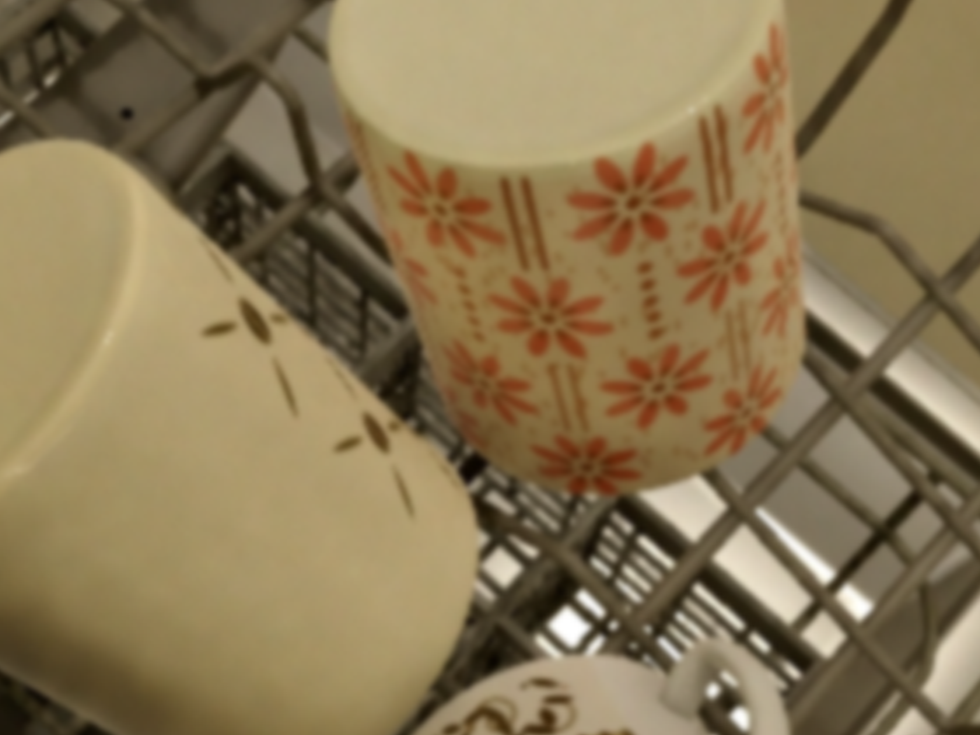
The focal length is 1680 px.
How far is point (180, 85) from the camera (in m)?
0.419
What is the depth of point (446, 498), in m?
0.309
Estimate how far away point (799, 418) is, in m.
0.753
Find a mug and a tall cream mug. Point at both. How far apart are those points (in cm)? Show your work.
Mug: at (645, 299), depth ≈ 29.7 cm
Tall cream mug: at (250, 645), depth ≈ 27.5 cm
Offset in the image plane ≈ 8.9 cm
Depth offset = 29.7 − 27.5 = 2.2 cm
Straight-line distance = √(offset in the image plane² + depth offset²) = √(8.9² + 2.2²) = 9.2 cm
